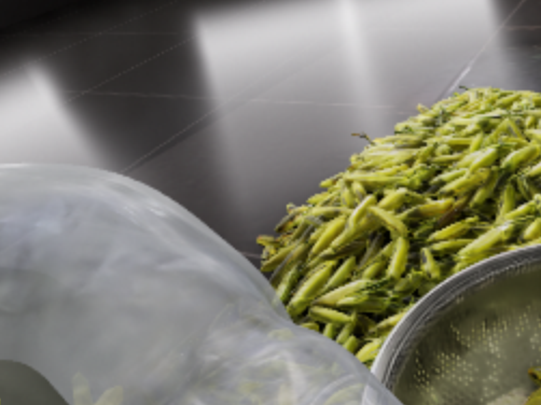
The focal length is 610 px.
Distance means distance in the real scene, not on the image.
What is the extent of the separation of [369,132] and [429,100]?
111mm

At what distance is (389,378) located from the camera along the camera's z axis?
30.8 cm

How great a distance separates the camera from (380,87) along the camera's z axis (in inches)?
34.42

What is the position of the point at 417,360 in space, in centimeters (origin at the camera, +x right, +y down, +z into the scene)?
(8.4, 9.0, 34.6)

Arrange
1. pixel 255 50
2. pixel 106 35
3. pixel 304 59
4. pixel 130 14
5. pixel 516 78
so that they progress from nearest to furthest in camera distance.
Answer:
pixel 516 78 < pixel 304 59 < pixel 255 50 < pixel 106 35 < pixel 130 14

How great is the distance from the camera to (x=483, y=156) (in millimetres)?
485

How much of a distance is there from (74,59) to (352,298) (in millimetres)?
1124

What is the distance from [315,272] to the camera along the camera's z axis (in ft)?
1.574

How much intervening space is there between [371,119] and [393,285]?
372 mm

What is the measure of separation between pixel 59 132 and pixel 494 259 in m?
0.801

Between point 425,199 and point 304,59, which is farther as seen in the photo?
point 304,59

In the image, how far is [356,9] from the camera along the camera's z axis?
1.280 m

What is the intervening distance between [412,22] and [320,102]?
366 mm

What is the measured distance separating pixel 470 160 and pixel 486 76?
38.5 cm

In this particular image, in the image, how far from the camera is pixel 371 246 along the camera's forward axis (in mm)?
479

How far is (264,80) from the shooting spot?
39.69 inches

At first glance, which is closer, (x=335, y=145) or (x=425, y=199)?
(x=425, y=199)

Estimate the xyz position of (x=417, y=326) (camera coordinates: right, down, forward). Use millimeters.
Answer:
(80, 68, 331)

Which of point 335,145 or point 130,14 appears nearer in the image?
point 335,145

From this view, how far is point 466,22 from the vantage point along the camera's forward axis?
1.049 metres

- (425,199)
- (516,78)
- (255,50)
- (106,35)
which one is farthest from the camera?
(106,35)

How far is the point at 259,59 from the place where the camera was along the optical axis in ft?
3.660

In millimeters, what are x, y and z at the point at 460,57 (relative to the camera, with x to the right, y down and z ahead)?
(293, -225, 909)
